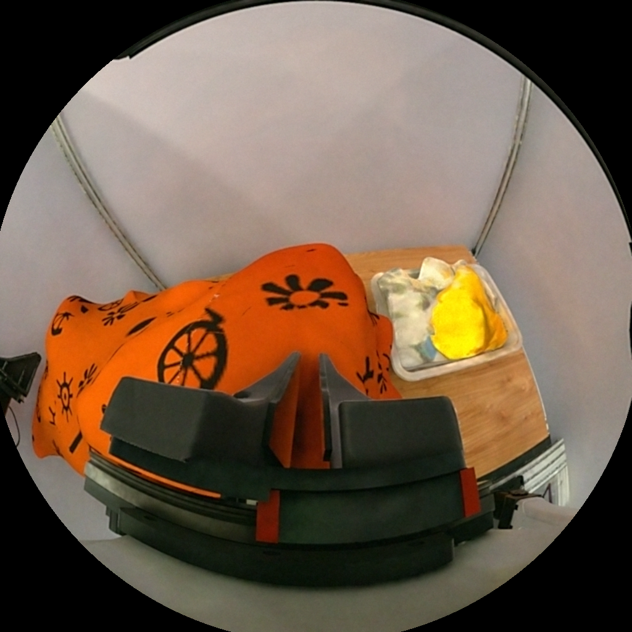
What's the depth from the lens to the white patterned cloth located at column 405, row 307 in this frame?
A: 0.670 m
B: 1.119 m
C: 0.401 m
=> C: 0.401 m
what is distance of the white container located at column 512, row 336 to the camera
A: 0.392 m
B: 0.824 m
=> A: 0.392 m
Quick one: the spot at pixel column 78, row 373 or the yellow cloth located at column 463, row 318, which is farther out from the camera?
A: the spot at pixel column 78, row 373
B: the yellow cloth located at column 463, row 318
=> B: the yellow cloth located at column 463, row 318
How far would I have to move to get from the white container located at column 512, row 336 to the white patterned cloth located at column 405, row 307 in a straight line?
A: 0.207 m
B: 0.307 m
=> B: 0.307 m
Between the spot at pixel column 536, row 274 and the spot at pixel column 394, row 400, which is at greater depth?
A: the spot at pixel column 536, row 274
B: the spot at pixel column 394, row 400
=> A: the spot at pixel column 536, row 274
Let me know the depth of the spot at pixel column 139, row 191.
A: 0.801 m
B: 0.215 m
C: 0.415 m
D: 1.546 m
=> C: 0.415 m
